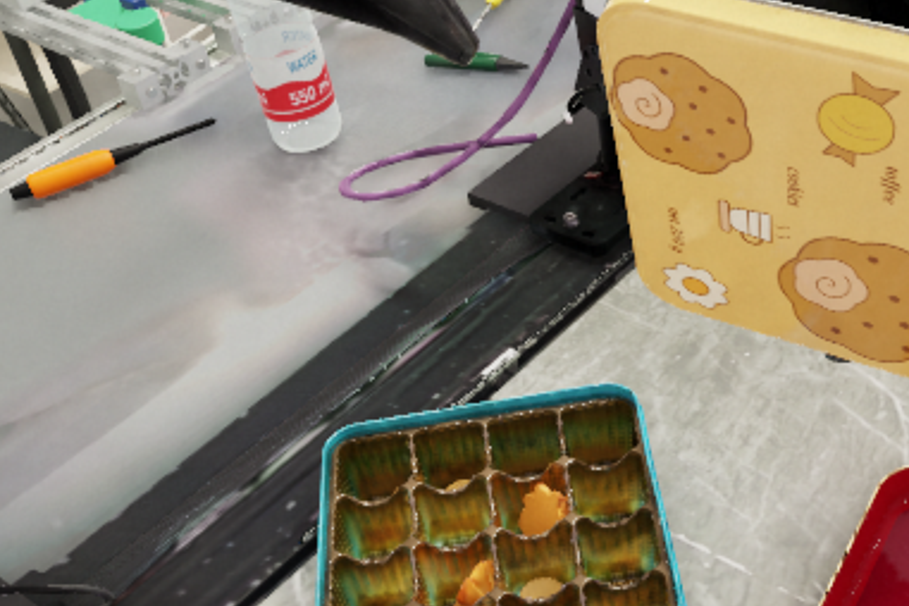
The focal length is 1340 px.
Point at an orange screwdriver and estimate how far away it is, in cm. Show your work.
Location: (94, 161)
Edge pixels: (12, 194), (216, 120)
Size in pixels = √((216 - 12)² + (194 - 120)²) = 217 px
True size ≈ 17.8 cm
Depth = focal length · true size / size in pixels = 1340 · 17.8 / 217 = 109.9 cm
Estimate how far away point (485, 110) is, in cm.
113.1
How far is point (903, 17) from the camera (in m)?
0.639
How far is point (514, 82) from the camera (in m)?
1.162
